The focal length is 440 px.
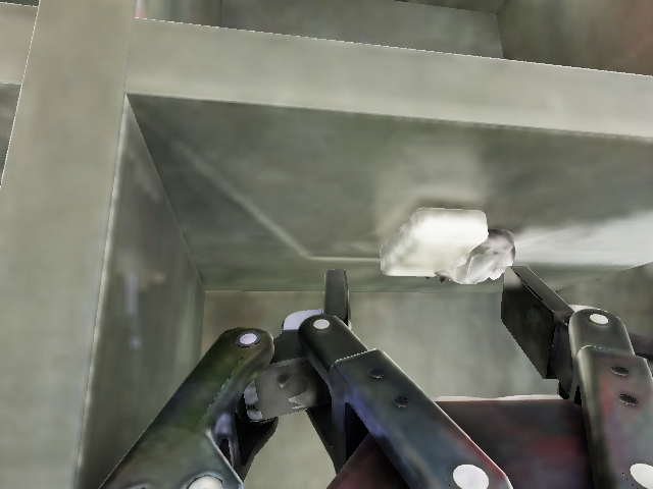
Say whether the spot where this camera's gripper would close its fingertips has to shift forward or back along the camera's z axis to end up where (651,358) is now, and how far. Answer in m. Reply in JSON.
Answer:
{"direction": "back", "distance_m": 0.058}

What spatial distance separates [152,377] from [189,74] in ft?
0.267

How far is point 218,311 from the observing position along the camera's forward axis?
27.2 centimetres

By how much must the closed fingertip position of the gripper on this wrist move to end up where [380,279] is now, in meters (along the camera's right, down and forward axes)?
(-0.004, 0.005, 0.093)

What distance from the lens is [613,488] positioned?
0.204ft

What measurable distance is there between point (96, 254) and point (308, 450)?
0.713 feet

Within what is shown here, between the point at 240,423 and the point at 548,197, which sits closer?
the point at 240,423

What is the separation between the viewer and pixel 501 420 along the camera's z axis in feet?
0.278

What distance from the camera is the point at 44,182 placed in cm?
8.0

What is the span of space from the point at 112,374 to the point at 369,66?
0.085 metres

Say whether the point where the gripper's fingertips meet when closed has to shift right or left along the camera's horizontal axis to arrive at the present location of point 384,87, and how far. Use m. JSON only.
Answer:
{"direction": "left", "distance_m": 0.022}

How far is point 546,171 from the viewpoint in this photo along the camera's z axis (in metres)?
0.128

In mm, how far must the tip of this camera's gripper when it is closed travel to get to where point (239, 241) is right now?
76

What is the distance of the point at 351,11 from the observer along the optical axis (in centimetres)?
36.2

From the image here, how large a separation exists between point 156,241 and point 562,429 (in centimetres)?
10.6

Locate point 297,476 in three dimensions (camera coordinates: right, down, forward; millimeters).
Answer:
(-17, 132, 253)

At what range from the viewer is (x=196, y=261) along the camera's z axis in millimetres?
210

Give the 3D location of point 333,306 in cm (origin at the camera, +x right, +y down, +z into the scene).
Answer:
(0.2, 1.8, 13.0)

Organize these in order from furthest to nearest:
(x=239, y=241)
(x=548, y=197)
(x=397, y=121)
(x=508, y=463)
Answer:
(x=239, y=241), (x=548, y=197), (x=397, y=121), (x=508, y=463)

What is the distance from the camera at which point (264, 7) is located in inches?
13.70

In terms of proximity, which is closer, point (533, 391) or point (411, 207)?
point (411, 207)

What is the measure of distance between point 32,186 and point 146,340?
0.164 ft

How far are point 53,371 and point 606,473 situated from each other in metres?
0.086

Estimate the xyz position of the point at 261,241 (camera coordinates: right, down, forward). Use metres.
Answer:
(-0.027, -0.001, 0.184)

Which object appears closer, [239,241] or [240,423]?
[240,423]

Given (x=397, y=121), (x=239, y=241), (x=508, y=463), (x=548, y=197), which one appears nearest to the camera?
(x=508, y=463)

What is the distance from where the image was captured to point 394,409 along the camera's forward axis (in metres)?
0.078
